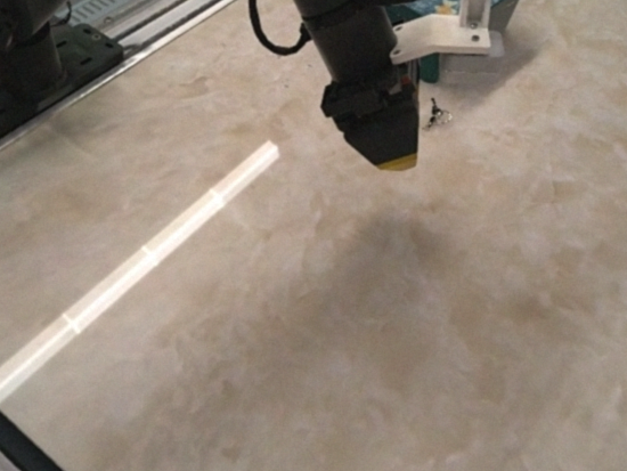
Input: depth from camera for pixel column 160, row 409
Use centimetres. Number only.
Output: 43.0
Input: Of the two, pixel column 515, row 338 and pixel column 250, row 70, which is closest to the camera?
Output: pixel column 515, row 338
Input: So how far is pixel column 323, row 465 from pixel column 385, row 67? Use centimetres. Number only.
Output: 29.4
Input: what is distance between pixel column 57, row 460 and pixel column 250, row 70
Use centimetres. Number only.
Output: 44.7
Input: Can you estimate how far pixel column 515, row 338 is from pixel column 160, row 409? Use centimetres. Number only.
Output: 29.9
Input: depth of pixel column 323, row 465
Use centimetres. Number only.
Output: 42.4
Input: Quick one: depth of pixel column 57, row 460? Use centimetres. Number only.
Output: 40.0
